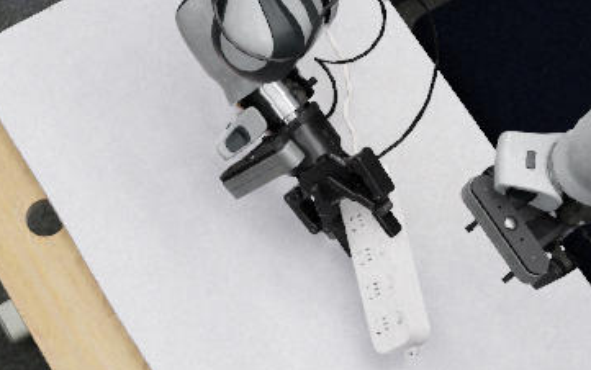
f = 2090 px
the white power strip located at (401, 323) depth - 2.4 meters
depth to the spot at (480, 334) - 2.5 meters
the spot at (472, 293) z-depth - 2.5 meters
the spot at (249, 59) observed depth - 2.2 meters
